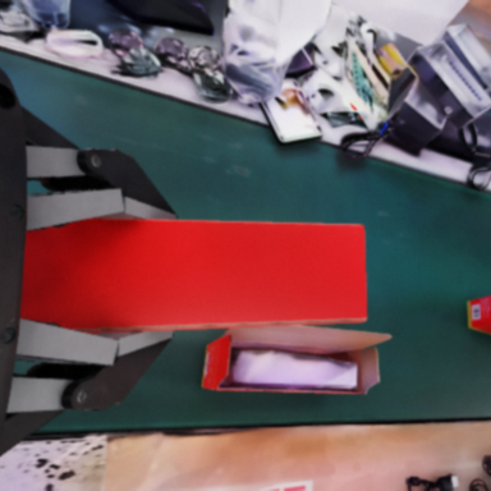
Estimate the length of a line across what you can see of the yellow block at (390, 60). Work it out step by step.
Physical size ≈ 6.8 cm
Edges: (381, 46), (400, 75)
Apparent size = √((400 − 381)² + (75 − 46)²) = 35 px
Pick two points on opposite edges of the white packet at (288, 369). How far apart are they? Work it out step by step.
Physical size ≈ 3.5 cm
Edges: (288, 388), (289, 350)
Apparent size = √((289 − 288)² + (388 − 350)²) = 38 px
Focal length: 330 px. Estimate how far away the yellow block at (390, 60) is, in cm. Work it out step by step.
Distance = focal length × physical size / apparent size = 330 × 6.8 / 35 = 64.1 cm
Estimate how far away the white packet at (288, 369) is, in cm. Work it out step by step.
Distance = focal length × physical size / apparent size = 330 × 3.5 / 38 = 30.4 cm
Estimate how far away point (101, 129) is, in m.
0.407
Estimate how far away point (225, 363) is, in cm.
27.0
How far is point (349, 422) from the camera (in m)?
0.399
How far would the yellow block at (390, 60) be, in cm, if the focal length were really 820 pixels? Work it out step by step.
Distance = focal length × physical size / apparent size = 820 × 6.8 / 35 = 159.3 cm
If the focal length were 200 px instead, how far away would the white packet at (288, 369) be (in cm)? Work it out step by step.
Distance = focal length × physical size / apparent size = 200 × 3.5 / 38 = 18.4 cm
